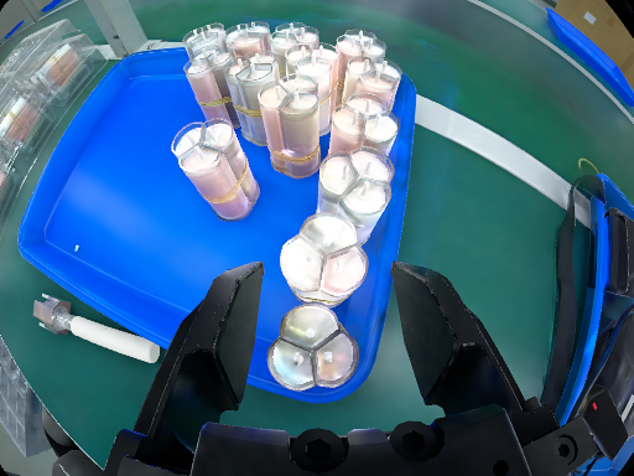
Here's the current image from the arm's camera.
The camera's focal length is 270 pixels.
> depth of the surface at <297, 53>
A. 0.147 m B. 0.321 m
A
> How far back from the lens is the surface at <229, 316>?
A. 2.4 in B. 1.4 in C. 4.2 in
A
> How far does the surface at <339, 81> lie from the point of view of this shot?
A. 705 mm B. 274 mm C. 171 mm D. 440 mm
C
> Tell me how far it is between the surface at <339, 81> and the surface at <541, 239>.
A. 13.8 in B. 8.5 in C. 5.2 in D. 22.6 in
B
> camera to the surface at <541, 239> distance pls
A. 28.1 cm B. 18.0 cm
B
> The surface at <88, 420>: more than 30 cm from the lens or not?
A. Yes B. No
B
